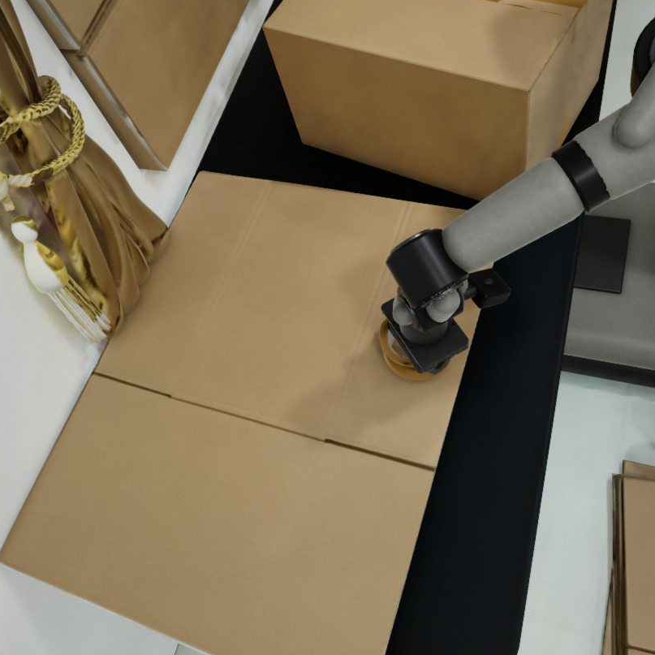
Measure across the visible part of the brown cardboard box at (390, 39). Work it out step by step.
True size ~ 51.7 cm
Edge pixels: (269, 17), (598, 78)
Apparent size = sqrt((598 - 269)**2 + (78 - 17)**2) = 335 px
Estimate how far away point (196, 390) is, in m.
0.992
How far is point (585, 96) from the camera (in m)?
1.094
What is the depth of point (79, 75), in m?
0.945
